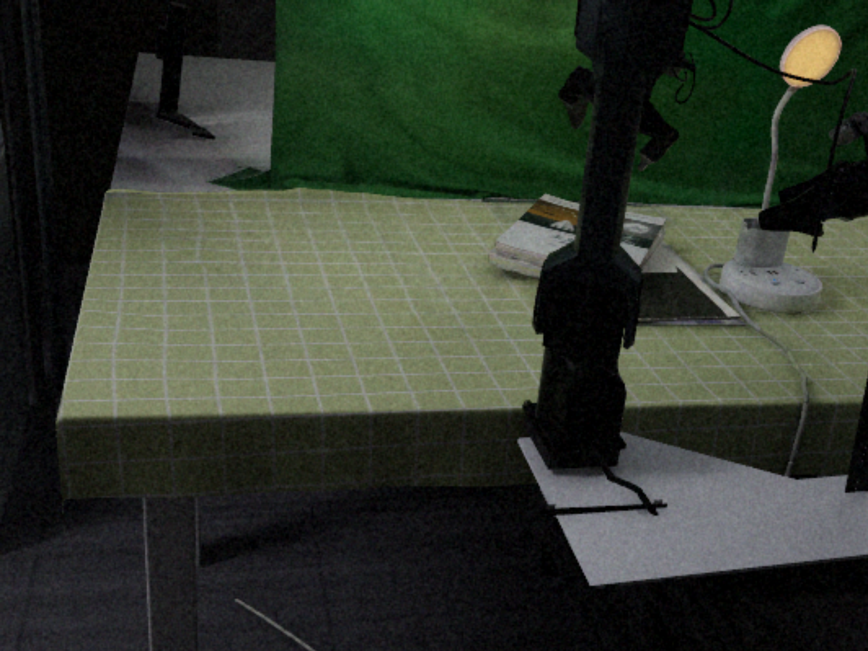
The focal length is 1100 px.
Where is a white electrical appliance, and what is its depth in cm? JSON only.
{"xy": [767, 287], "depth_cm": 144.2}
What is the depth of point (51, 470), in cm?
224.3
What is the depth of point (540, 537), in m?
2.24
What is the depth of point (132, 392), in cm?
106.2
